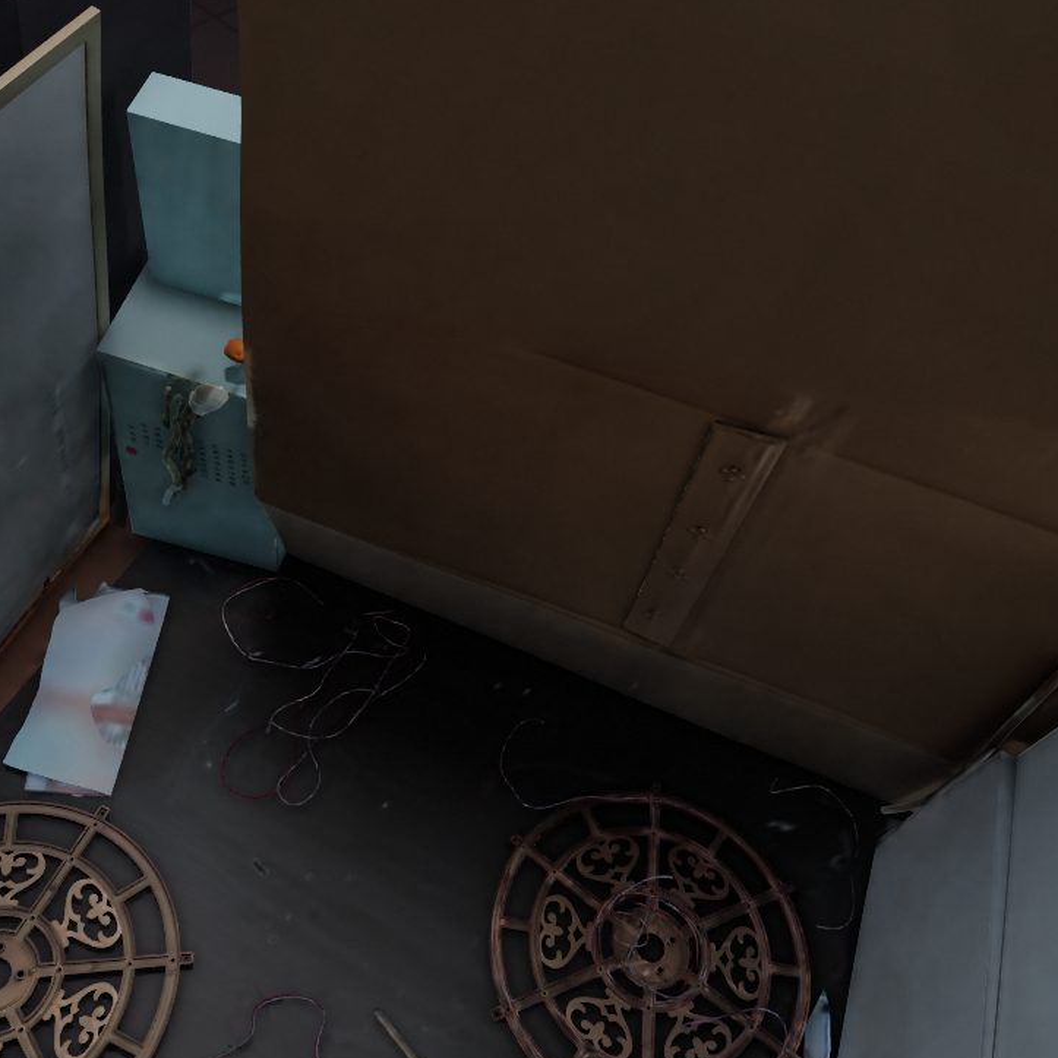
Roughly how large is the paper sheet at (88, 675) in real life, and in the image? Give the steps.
True size ~ 18.5 cm
Edges: (52, 793), (115, 588)
Apparent size = sqrt((115 - 52)**2 + (793 - 588)**2) = 214 px
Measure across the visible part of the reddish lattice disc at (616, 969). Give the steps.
True size ~ 26.3 cm
Edges: (496, 991), (804, 937)
Apparent size = sqrt((804 - 496)**2 + (991 - 937)**2) = 313 px
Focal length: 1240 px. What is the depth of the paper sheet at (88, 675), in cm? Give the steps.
Distance from the camera = focal length * true size / apparent size = 1240 * 18.5 / 214 = 107.2 cm
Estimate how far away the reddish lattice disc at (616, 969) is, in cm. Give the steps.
Distance from the camera = focal length * true size / apparent size = 1240 * 26.3 / 313 = 104.2 cm
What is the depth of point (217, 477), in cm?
106.7
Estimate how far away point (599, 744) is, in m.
1.116
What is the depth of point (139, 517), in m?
1.150
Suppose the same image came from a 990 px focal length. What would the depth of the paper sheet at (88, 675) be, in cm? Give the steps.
Distance from the camera = focal length * true size / apparent size = 990 * 18.5 / 214 = 85.6 cm
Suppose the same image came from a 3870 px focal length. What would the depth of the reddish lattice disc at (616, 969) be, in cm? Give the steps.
Distance from the camera = focal length * true size / apparent size = 3870 * 26.3 / 313 = 325.2 cm
